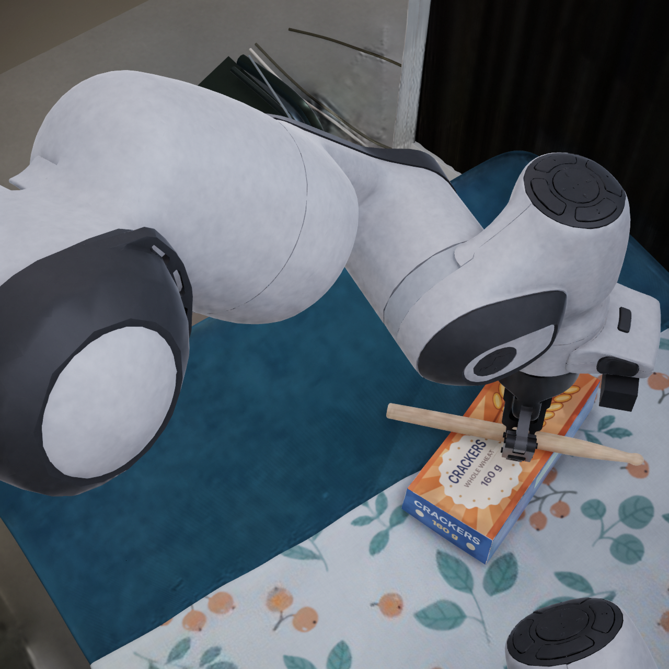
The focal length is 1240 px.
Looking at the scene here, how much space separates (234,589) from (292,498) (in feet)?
0.33

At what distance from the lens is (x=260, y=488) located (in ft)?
3.78

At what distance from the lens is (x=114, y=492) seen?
1151mm

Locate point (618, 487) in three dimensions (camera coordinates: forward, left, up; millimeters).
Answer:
(1145, -263, -142)

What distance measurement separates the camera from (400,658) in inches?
41.88

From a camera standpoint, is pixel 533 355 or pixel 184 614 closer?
pixel 533 355

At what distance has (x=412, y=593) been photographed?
3.590 ft

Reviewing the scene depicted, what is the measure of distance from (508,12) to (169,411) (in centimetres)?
121.9

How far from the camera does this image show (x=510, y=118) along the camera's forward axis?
1761mm

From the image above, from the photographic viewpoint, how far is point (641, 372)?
928 mm

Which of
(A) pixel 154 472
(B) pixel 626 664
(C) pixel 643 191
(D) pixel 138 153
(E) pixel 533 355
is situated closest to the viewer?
(D) pixel 138 153

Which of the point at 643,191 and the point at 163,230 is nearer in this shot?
the point at 163,230

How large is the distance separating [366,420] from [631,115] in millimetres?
637

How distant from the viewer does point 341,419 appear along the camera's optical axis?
46.79 inches

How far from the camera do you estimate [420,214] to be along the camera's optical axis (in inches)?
33.12

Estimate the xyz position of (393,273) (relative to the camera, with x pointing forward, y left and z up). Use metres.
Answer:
(0.834, -0.040, 0.041)

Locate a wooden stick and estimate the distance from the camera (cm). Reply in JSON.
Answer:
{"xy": [450, 424], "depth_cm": 111.3}

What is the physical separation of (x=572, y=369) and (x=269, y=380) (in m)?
0.37
